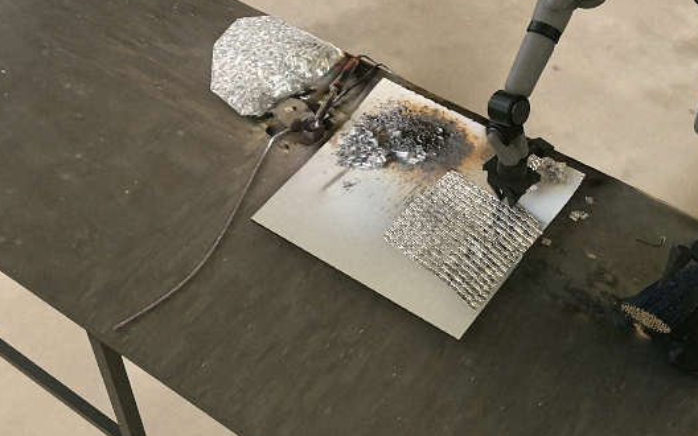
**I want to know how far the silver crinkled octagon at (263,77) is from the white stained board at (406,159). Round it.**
0.4 metres

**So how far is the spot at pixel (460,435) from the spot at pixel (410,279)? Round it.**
0.3 metres

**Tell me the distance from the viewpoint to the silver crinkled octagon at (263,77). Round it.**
2.6 metres

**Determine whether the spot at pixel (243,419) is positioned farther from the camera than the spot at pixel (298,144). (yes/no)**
no

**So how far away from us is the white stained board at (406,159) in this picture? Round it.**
2.4 metres

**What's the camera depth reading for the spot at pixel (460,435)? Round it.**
2.1 metres

